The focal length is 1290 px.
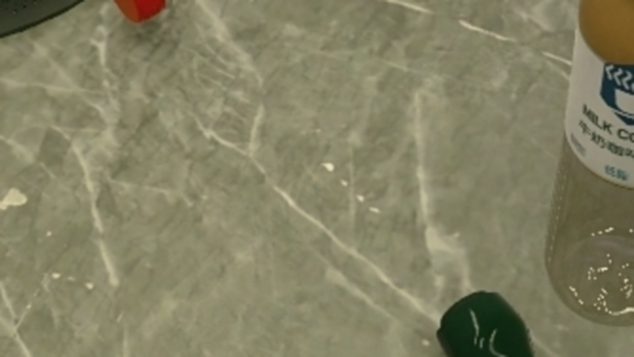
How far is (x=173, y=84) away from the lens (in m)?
0.584

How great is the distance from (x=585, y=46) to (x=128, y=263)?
21.6 centimetres

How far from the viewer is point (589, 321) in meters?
0.483

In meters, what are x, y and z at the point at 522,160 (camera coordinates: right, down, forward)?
(0.085, -0.007, 0.537)

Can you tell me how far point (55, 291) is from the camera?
514 millimetres

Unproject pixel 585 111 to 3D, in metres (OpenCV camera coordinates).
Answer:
(0.083, -0.021, 0.405)

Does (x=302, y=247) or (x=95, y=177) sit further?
(x=95, y=177)

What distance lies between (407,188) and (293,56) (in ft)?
0.312

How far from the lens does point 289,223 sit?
0.526 metres

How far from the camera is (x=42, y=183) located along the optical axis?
55.2cm

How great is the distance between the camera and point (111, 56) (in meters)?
0.600

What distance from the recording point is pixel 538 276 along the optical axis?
0.499 m

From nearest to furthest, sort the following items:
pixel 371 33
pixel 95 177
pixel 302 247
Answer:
1. pixel 302 247
2. pixel 95 177
3. pixel 371 33

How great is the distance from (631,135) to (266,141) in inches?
7.78

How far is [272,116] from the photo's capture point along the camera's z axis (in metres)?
0.565

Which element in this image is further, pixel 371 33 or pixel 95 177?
pixel 371 33

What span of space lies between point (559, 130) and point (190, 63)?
168mm
